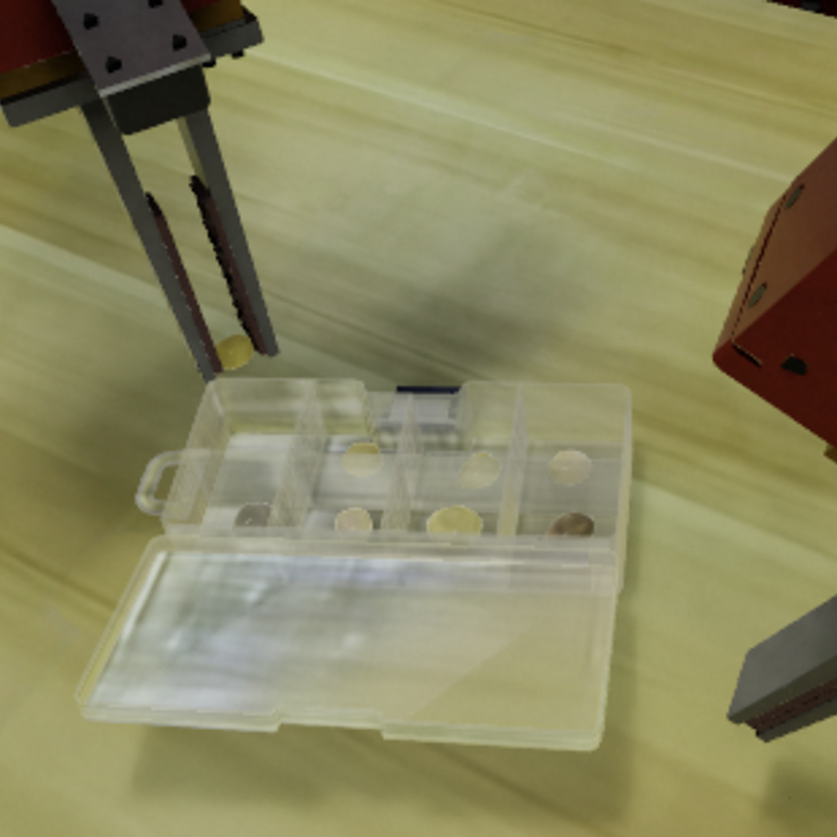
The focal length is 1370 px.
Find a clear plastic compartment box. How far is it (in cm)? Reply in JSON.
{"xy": [338, 603], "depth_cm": 38.8}
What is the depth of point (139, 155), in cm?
58.1
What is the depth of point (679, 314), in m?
0.492
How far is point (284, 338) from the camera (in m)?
0.500
